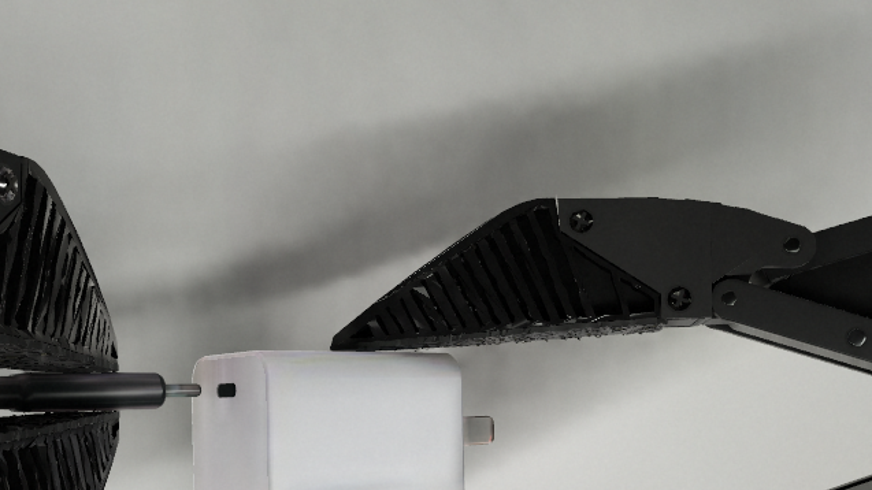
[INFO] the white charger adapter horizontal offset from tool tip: Right 4.0 centimeters.
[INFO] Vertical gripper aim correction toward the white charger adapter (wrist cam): Down.
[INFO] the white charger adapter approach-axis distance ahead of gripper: 1.4 centimeters.
